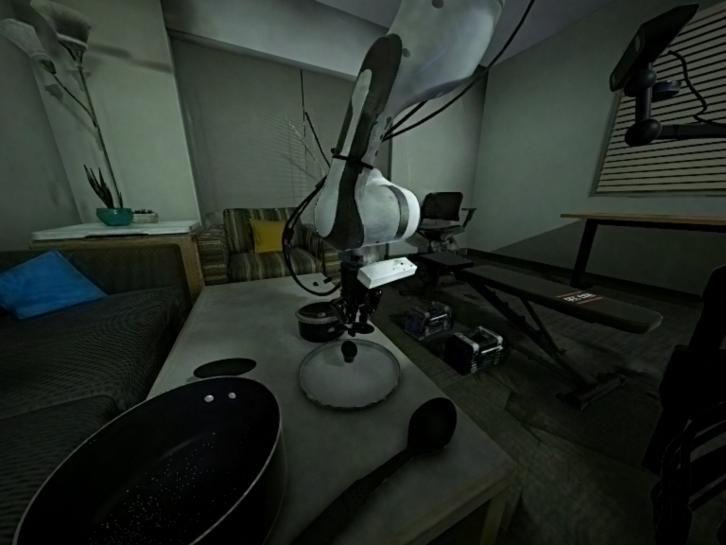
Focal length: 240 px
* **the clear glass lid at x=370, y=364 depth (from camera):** 53 cm
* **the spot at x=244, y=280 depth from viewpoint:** 149 cm
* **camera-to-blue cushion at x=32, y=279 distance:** 85 cm
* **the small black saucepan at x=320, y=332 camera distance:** 64 cm
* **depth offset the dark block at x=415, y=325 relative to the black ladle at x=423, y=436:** 109 cm
